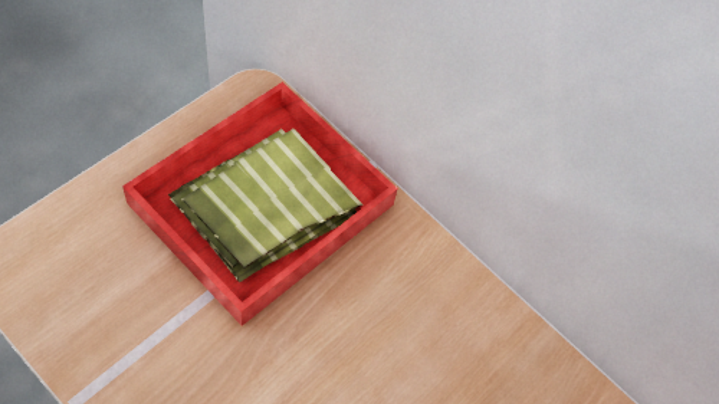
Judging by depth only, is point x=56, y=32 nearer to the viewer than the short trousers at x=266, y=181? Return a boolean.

False

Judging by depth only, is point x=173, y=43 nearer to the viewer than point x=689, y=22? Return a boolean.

False

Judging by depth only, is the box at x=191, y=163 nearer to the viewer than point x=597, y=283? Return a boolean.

False

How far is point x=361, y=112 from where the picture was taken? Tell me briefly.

The photo places point x=361, y=112 at a depth of 101.1 cm.

